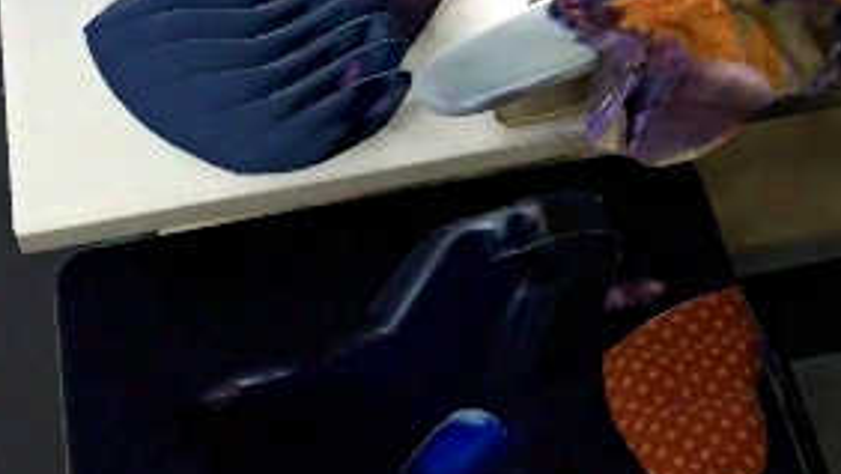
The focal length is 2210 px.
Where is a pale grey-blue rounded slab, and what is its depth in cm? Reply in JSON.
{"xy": [487, 61], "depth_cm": 262.5}
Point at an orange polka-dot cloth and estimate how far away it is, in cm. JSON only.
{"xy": [717, 436], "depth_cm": 262.6}
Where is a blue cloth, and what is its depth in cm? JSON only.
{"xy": [484, 436], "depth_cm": 264.8}
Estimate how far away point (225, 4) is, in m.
2.795
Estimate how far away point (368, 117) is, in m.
2.663
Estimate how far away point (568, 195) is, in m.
2.762
